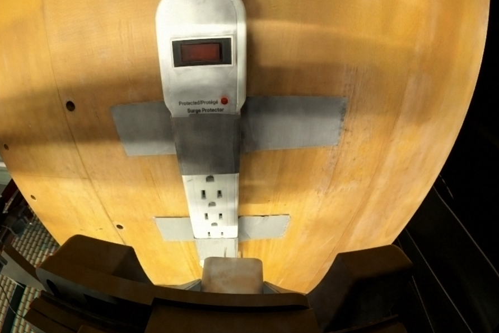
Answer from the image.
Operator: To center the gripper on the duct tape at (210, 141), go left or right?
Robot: left
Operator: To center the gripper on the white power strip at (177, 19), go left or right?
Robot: left
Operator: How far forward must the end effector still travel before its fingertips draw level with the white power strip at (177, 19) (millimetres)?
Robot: 8 millimeters
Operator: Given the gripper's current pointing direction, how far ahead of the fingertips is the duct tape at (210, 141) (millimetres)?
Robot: 35 millimeters
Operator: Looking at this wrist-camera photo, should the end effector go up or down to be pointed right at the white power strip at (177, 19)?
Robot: up
